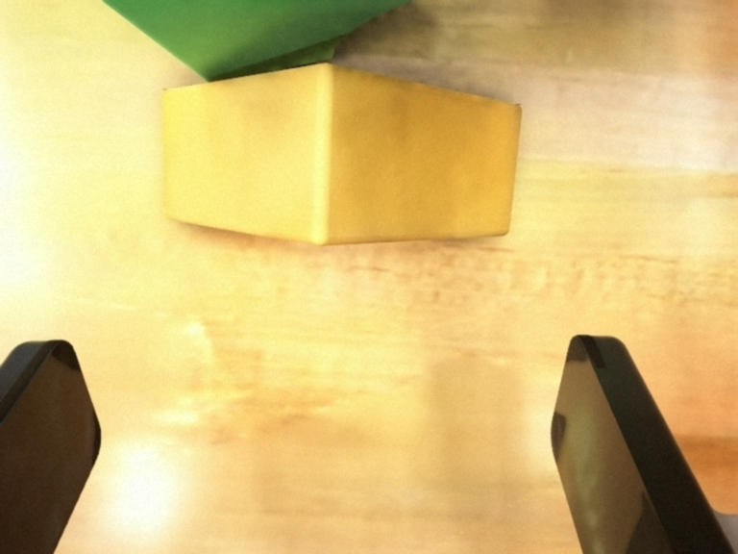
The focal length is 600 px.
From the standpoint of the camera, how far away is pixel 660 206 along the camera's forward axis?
17.5 cm

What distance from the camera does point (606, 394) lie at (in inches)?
2.75

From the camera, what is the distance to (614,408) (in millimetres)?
68

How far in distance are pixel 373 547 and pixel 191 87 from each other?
0.147 meters

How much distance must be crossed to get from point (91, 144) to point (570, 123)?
138mm

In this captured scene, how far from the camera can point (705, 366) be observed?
181 millimetres

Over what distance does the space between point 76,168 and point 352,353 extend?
97mm

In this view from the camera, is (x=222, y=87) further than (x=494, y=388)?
No

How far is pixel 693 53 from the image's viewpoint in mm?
170

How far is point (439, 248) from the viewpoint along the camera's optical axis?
17.6 cm

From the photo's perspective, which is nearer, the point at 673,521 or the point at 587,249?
the point at 673,521

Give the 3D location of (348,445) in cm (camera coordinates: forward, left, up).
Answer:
(18.4, 0.6, -5.2)

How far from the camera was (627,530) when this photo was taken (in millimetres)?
63

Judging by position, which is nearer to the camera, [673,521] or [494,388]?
[673,521]

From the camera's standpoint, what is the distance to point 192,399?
7.16 inches

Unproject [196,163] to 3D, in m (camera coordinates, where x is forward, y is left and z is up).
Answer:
(0.159, 0.046, 0.030)

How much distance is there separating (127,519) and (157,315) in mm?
66
